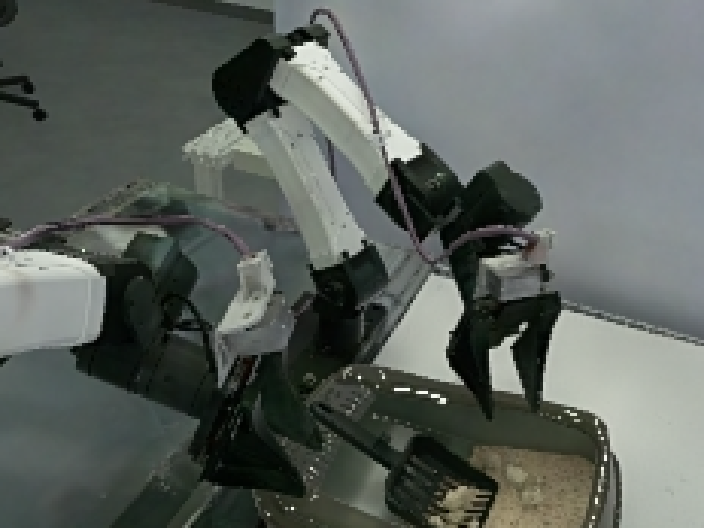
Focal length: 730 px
Question: how far between the surface at (x=432, y=353) and the black slotted litter scoop at pixel (x=465, y=471)
Use centimetres. Reply in plain English.
Answer: Somewhere around 23.8 cm.

Question: how far between the surface at (x=286, y=141) and the surface at (x=602, y=332)
Use centimetres. Reply in plain English.
Answer: Somewhere around 55.0 cm.

Question: how far between the surface at (x=556, y=368) and the surface at (x=490, y=110)
Use centimetres. Reply in plain English.
Answer: Somewhere around 38.9 cm.

Question: how far between the surface at (x=25, y=520) and the surface at (x=414, y=323)
Use centimetres. Reply in plain English.
Answer: Somewhere around 55.0 cm.

Question: From this vantage point, how far off is the surface at (x=556, y=368) (centimetres)? Reply in plain English.
Answer: 99.0 cm from the camera.

Question: What's farther from the viewpoint: the surface at (x=490, y=110) or the surface at (x=25, y=520)? Reply in plain English.
Answer: I think the surface at (x=490, y=110).

